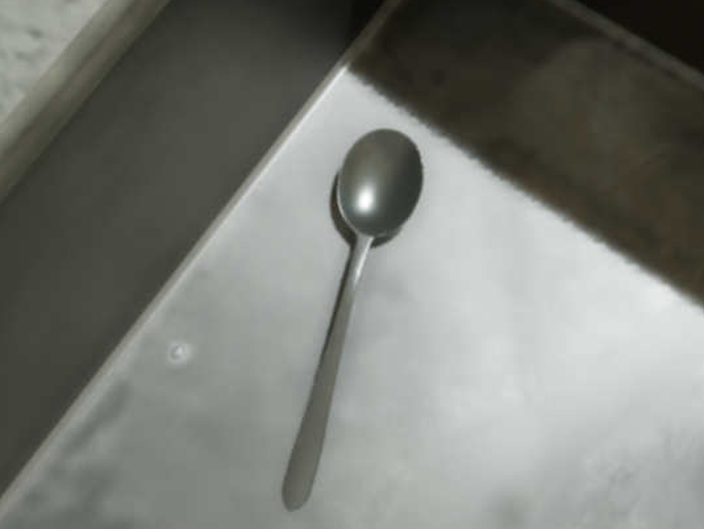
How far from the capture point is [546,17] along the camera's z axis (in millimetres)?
415

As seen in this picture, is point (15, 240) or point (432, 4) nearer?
point (15, 240)

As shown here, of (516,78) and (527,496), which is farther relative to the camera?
(516,78)

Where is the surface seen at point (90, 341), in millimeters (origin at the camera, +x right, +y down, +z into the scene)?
(-103, 30, 368)

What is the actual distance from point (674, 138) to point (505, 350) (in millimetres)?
118

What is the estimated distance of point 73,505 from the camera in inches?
14.96

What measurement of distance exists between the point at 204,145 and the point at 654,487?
0.728 feet

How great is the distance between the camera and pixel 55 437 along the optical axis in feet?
1.268

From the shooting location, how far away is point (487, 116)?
0.408 m

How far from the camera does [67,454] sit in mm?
385

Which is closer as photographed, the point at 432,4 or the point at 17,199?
the point at 17,199

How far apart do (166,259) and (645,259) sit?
7.86 inches

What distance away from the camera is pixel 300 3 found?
356mm

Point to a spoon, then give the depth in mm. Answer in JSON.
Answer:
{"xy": [392, 194], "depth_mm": 399}

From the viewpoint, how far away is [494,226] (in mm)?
395

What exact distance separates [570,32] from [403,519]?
8.83 inches

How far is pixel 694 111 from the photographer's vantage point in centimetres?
39.7

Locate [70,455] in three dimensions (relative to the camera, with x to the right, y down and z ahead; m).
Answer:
(-0.116, 0.079, 0.385)
